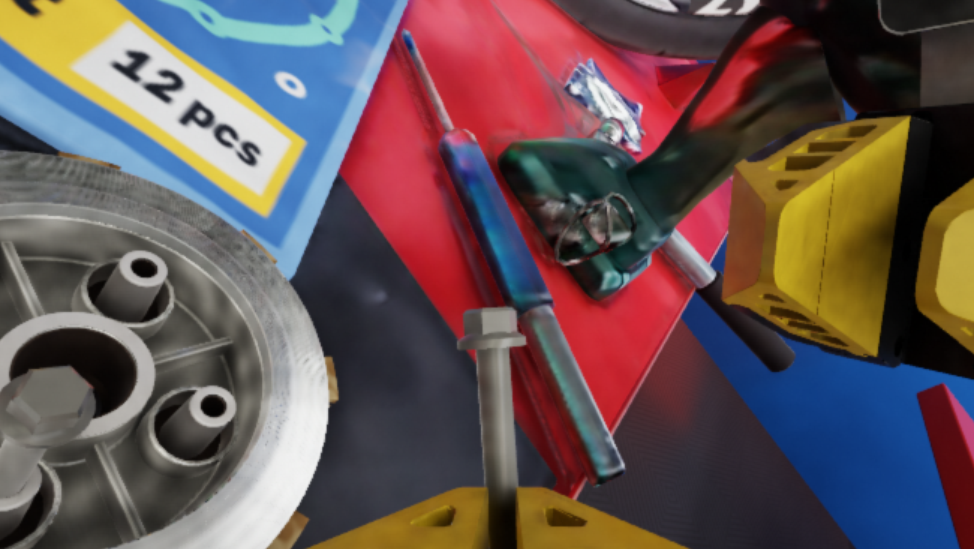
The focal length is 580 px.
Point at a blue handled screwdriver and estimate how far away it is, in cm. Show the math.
Location: (469, 158)
Edge pixels: (487, 264), (527, 245)
Apparent size = √((527 - 487)² + (264 - 245)²) = 44 px
Actual size ≈ 2.2 cm
Distance from the camera = focal length · actual size / apparent size = 580 · 2.2 / 44 = 29.0 cm
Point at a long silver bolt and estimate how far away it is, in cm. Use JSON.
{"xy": [492, 372], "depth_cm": 9.4}
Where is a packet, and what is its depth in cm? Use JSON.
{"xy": [600, 92], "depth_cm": 54.1}
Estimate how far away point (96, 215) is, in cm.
13.7
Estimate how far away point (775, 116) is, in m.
0.293
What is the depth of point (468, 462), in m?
0.216
